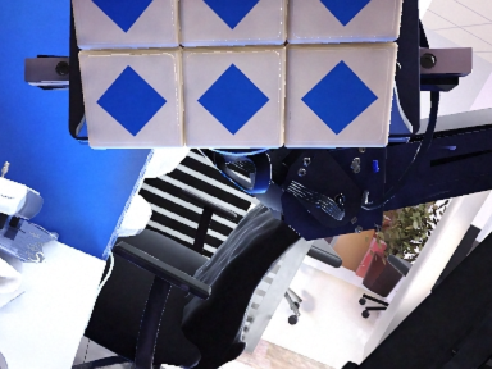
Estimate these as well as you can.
Input: Looking at the gripper, is the point at 395,35 off to its left or its right? Tell me briefly.
Output: Right, no doubt.
Input: Does the extended centerline of the gripper come within 40 millimeters of the point at 404,33?
Output: No
Input: From the tips of the fingers, how far forward along the approach axis is the point at 395,35? Tell me briefly.
Output: Looks like 29 millimeters.
Input: Give the two-axis move, ignoring depth, that centers the gripper on the point at 171,94. Tell me briefly.
Output: Correction is 4 millimeters left and 22 millimeters up.
Input: up or down in the cam view to aim at the point at 395,35
Tell me briefly.
Output: Up.
